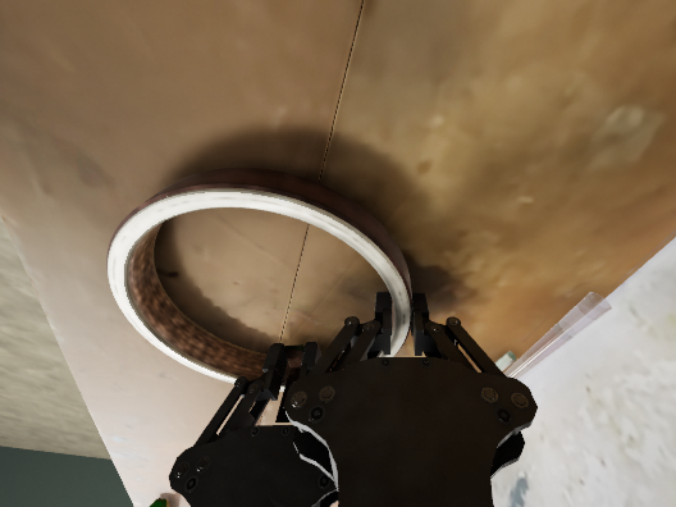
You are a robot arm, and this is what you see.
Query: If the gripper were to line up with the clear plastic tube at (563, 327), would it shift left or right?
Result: I'm going with right.
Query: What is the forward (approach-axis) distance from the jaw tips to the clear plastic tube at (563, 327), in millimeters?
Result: 5 mm forward.
